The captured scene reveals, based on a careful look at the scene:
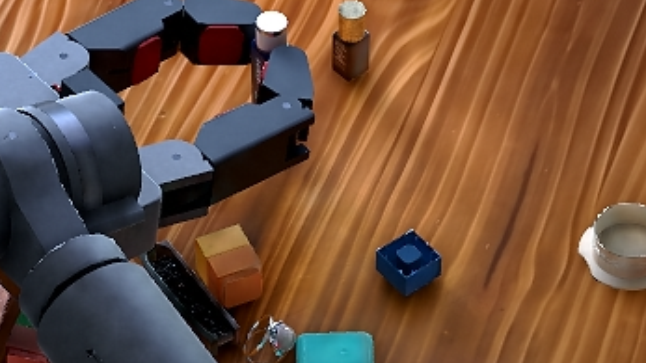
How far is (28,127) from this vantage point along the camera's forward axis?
215.3 cm

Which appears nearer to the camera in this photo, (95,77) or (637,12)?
(95,77)

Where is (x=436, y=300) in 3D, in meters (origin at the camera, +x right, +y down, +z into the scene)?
(0.076, 0.080, 2.557)

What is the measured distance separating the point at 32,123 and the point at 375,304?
452 mm

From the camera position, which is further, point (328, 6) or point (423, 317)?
point (328, 6)

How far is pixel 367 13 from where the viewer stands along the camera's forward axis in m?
2.741

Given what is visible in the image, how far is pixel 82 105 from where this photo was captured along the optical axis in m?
2.186

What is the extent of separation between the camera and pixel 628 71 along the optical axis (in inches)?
106.45

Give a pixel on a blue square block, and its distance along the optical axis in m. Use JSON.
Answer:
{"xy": [417, 268], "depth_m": 2.558}

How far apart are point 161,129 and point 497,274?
0.878 feet

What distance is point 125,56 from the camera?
257.4cm

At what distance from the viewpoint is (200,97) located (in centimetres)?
268.3

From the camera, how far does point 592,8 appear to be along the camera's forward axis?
2747 millimetres

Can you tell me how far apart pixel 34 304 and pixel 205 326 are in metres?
0.417

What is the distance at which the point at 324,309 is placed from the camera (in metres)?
2.551

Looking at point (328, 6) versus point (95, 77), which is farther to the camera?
point (328, 6)

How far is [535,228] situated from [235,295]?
21.7 cm

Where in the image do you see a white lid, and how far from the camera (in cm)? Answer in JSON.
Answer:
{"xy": [635, 259], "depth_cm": 255.3}

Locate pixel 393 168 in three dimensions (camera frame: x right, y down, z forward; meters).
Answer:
(0.049, -0.009, 2.639)

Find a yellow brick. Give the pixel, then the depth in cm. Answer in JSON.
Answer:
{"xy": [205, 250], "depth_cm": 254.3}
